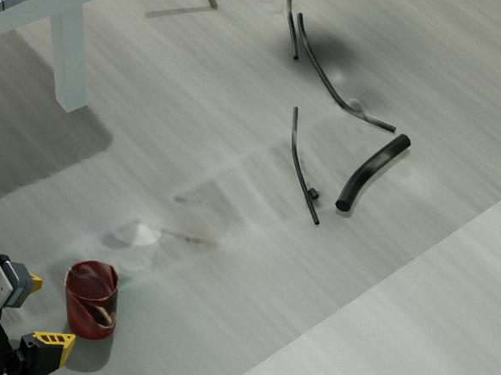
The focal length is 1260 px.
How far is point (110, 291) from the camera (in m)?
1.631
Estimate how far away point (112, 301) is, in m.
1.581
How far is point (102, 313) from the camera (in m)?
1.585
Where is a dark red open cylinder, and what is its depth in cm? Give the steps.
Pixel: (87, 312)
Edge pixels: (91, 260), (91, 339)
Size in the image = 339 - 260 = 79 px
True size ≈ 10.4 cm
Depth = focal length × true size / size in the image = 1260 × 10.4 / 79 = 165.9 cm
